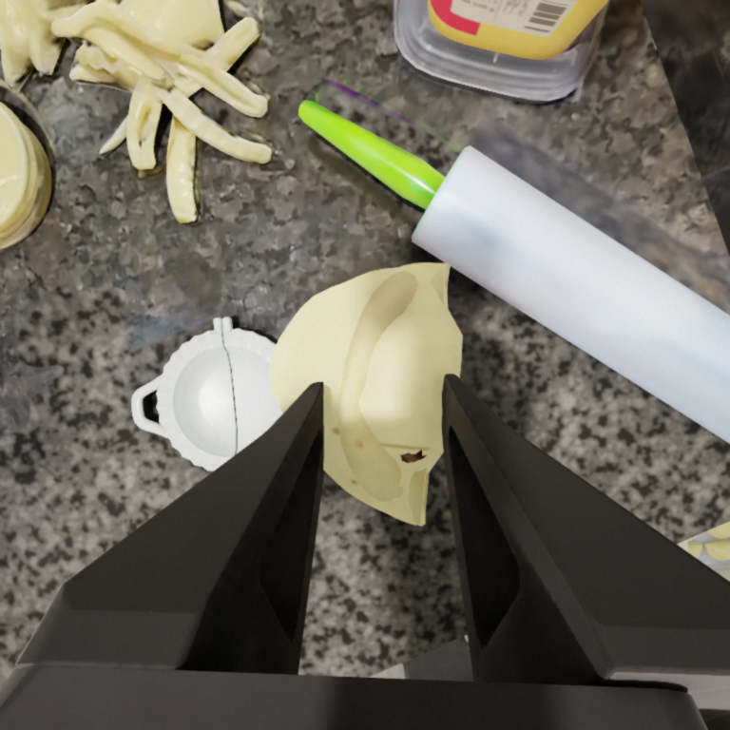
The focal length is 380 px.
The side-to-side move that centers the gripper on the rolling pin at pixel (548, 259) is 0.070m to the right.
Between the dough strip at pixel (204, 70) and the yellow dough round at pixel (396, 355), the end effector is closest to the yellow dough round.
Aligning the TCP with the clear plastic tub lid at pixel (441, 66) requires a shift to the right.
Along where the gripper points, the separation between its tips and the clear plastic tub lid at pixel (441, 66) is 0.171m.
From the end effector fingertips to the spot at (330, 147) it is 0.154m.
